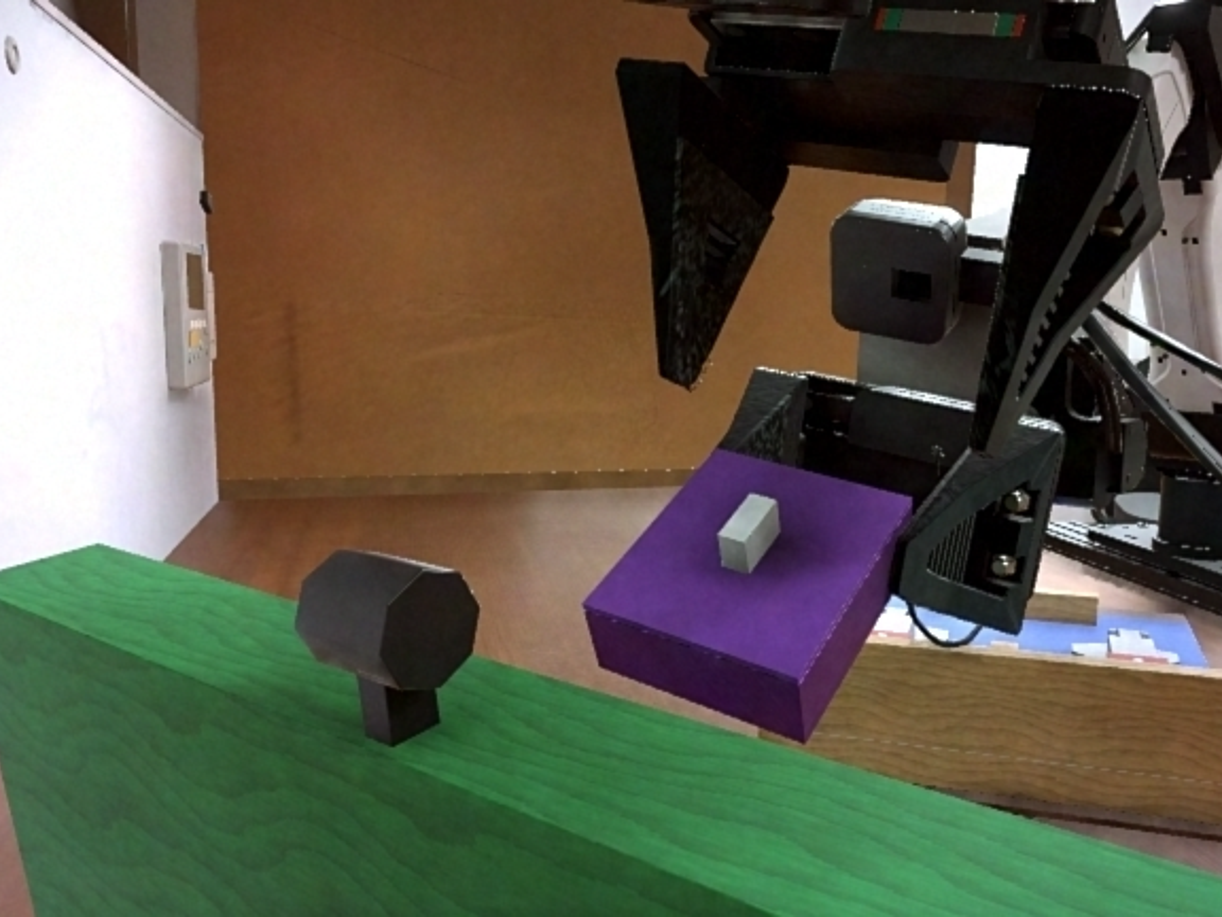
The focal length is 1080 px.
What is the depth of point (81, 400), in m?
0.661
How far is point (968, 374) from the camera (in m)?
0.382
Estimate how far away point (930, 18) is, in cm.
23.8
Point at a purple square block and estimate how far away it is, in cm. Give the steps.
Pixel: (762, 629)
Endpoints: (638, 538), (873, 627)
Span in the image = √((873 − 638)² + (627 − 538)²) = 251 px
Physical span ≈ 6.7 cm
Distance = focal length × physical span ÷ span in the image = 1080 × 6.7 ÷ 251 = 28.8 cm
